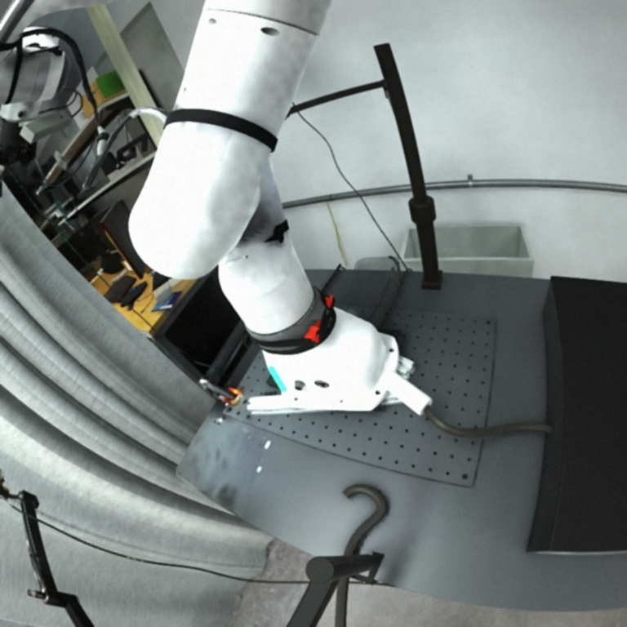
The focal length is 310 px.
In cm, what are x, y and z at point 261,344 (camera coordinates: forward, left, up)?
(42.2, 7.2, -4.3)

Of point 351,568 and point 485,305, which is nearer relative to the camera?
point 351,568

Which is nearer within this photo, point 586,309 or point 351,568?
point 351,568

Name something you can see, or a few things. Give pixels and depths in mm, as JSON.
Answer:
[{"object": "flat blue box", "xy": [163, 300], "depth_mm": 1593}]

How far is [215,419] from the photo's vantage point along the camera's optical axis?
1.869 ft

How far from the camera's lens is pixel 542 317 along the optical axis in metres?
0.46

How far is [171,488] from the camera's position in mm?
747

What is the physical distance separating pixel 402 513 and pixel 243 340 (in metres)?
2.02

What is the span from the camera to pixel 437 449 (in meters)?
0.38

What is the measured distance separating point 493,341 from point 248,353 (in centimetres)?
50.4

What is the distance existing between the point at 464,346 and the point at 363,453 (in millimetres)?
247

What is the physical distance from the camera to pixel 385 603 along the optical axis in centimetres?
86.2

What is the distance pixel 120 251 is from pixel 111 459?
1.07 metres

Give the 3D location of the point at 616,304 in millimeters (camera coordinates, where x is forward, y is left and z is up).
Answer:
(316, -484, 15)

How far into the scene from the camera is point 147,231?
0.714 ft

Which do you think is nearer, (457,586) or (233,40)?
(233,40)

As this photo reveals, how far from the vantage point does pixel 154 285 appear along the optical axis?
1.68 meters

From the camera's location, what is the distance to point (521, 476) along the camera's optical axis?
0.31m
